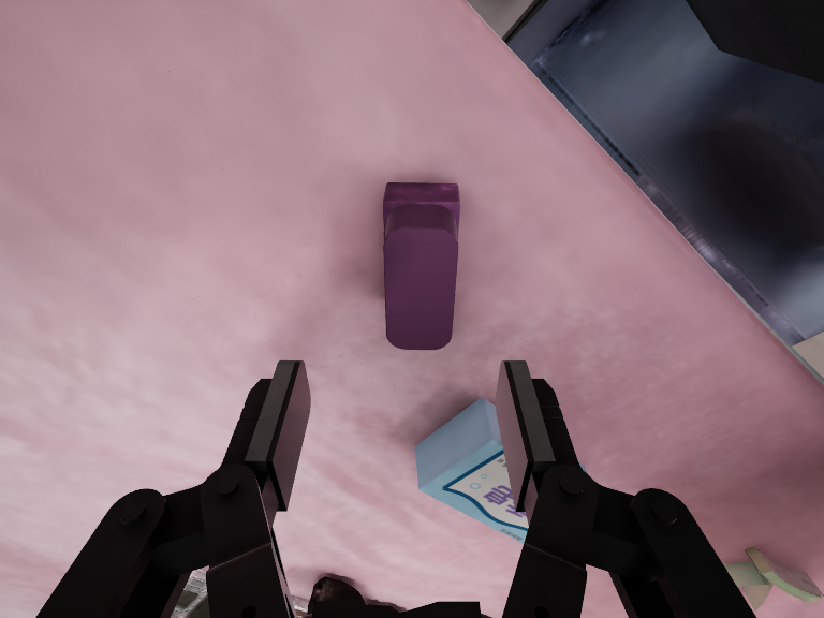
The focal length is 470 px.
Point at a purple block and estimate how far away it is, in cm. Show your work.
Position in the image: (422, 264)
Edges: (422, 182), (422, 349)
Size in pixels = 349 - 182 = 167 px
Physical size ~ 7.1 cm
Distance from the camera = focal length * physical size / size in pixels = 470 * 7.1 / 167 = 20.0 cm
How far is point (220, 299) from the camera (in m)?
0.244
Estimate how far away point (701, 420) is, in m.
0.289
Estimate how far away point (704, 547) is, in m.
0.095
